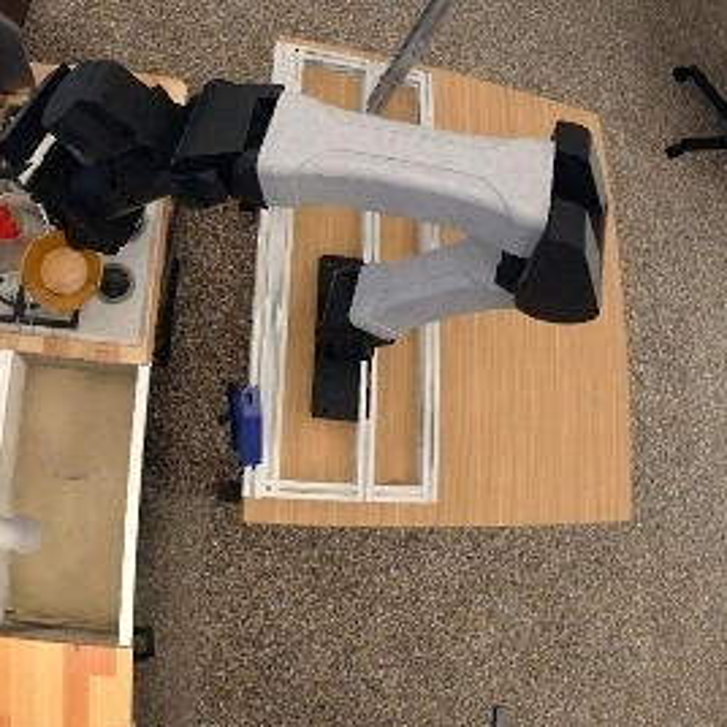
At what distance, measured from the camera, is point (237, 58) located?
4.617ft

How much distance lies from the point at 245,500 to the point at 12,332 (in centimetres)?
32.6

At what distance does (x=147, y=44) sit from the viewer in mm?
1340

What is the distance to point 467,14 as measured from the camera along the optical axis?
5.476 ft

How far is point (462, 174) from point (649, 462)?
142.2 cm

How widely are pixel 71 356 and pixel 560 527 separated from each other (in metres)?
1.16

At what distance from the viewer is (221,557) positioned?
120.3 cm

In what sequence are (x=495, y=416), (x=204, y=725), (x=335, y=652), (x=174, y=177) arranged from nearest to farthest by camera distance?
(x=174, y=177) < (x=495, y=416) < (x=204, y=725) < (x=335, y=652)

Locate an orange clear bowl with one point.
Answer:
[50,278]

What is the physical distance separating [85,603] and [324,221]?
1.857 ft

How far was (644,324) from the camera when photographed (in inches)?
65.00

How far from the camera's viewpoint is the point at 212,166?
39.7 centimetres

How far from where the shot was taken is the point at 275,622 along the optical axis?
1.21 metres

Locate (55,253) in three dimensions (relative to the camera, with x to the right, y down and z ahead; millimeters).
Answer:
(-302, -107, 593)

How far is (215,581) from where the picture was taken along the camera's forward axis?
46.86 inches

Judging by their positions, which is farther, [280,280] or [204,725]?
[204,725]

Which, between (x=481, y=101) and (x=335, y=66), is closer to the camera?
(x=335, y=66)

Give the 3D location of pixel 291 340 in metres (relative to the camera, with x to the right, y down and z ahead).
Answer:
(-0.085, -0.027, 0.774)
